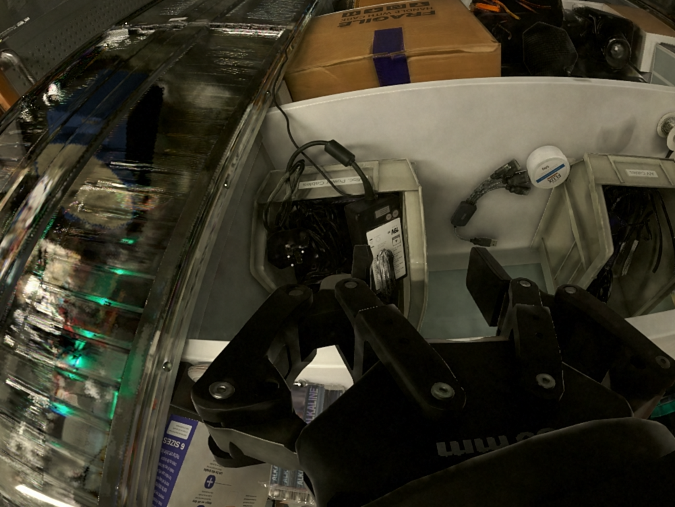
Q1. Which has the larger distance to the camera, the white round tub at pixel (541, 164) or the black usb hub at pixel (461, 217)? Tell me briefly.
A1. Probably the black usb hub.

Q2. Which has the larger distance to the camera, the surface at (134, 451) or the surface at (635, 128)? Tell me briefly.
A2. Probably the surface at (635, 128).

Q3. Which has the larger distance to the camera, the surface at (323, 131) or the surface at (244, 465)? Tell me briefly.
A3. Probably the surface at (323, 131).

